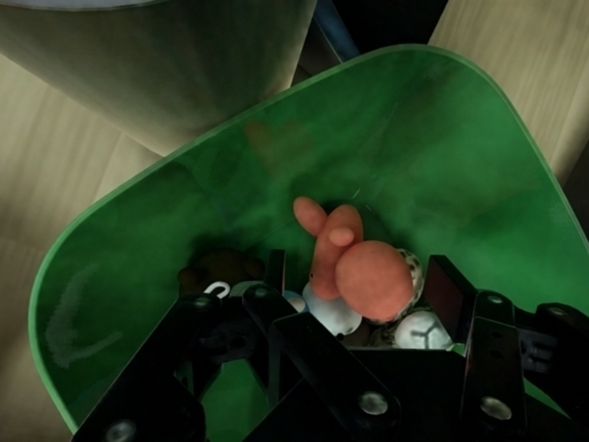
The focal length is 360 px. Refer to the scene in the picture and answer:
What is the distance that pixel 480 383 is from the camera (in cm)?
7.8

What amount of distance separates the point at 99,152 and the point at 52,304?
0.335 ft

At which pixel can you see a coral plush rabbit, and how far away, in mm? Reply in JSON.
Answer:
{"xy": [349, 258], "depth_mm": 163}

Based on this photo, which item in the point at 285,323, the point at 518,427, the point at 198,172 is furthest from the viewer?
the point at 198,172

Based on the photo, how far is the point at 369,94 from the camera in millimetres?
154

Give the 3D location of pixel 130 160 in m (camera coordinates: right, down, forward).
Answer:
(-0.090, -0.033, 0.201)

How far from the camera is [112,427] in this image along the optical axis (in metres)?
0.071

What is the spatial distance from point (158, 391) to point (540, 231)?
6.41 inches

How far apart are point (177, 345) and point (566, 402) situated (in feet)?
0.386

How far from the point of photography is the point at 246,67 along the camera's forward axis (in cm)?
8.9

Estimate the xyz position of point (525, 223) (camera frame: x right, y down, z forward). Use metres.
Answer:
(0.106, 0.001, 0.160)

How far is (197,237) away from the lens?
0.583 ft

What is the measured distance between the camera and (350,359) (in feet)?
0.275

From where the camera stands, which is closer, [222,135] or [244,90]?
[244,90]

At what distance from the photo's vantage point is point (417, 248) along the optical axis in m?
0.209

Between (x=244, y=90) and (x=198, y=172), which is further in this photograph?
(x=198, y=172)

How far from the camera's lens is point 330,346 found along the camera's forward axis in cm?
8.8

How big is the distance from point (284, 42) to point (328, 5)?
9.3cm
